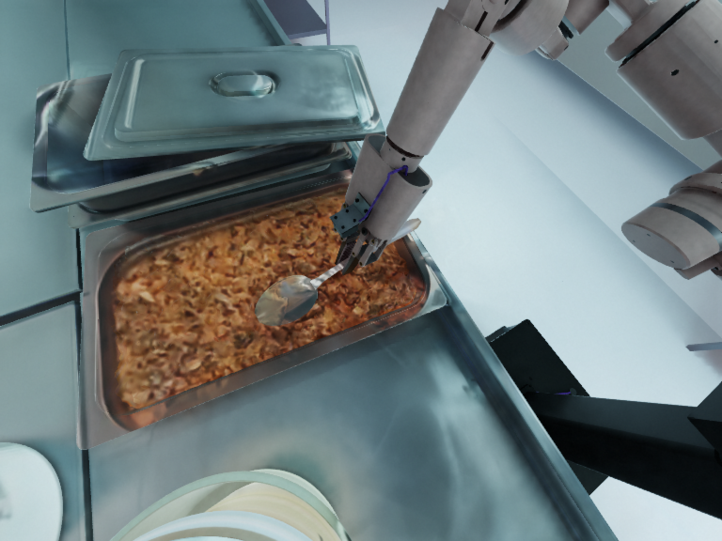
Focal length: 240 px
1. The steel serving spoon seen at (303, 297) is how far from the camera? Answer in a sentence.
The depth of the steel serving spoon seen at (303, 297) is 0.385 m.
2. Figure out whether the spot at pixel (23, 196) or the spot at pixel (41, 309) is nearer the camera. Answer in a sentence.
Checking the spot at pixel (41, 309) against the spot at pixel (23, 196), the one with less depth is the spot at pixel (41, 309).
3. Looking at this photo, what's the depth of the steel pan cover seen at (324, 108)? Answer in a sentence.
The scene depth at the steel pan cover seen at (324, 108) is 0.457 m.
4. Need the closer of the spot at pixel (663, 465) and the spot at pixel (380, 511) to the camera. Answer in a sentence.
Between the spot at pixel (663, 465) and the spot at pixel (380, 511), the lens is nearest to the spot at pixel (380, 511).
5. What's the camera depth reading for the steel tray seen at (78, 217)? Answer in a sentence.
In camera coordinates, the steel tray seen at (78, 217) has a depth of 0.418 m.
6. i need the depth for the spot at pixel (290, 239)
Answer in a sentence.
The photo places the spot at pixel (290, 239) at a depth of 0.451 m.
7. Quick one: depth of the spot at pixel (149, 454)? Tell me briefly.
The spot at pixel (149, 454) sits 0.342 m from the camera.
